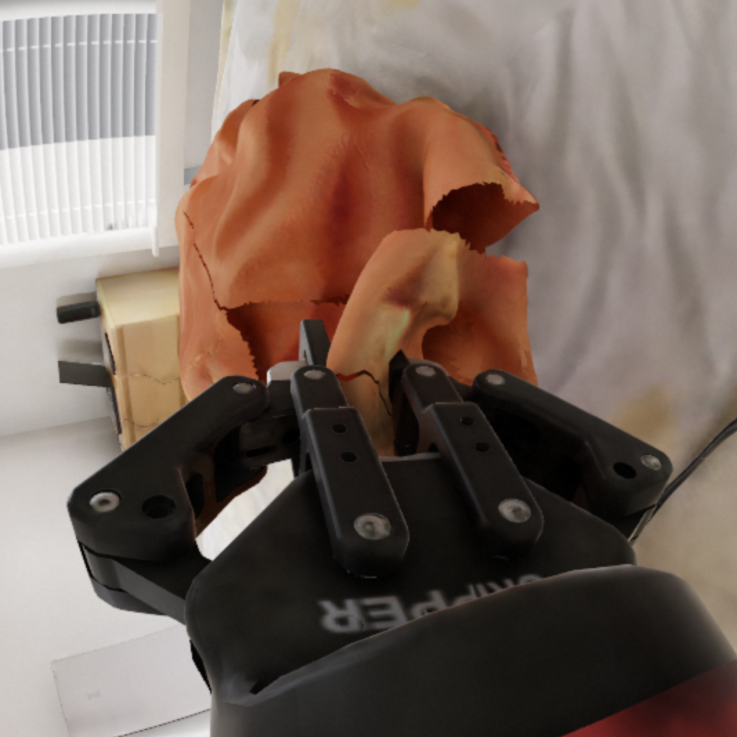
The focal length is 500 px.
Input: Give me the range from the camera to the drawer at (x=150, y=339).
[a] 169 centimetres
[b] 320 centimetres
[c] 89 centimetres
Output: a
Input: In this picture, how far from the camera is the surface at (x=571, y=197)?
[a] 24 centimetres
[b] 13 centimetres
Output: a
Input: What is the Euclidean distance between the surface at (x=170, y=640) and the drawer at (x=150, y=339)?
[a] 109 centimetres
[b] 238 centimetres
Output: a
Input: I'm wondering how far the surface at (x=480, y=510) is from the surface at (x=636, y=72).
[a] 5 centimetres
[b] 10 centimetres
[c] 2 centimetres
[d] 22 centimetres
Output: d
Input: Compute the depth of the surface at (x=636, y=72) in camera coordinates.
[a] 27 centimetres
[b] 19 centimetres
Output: b
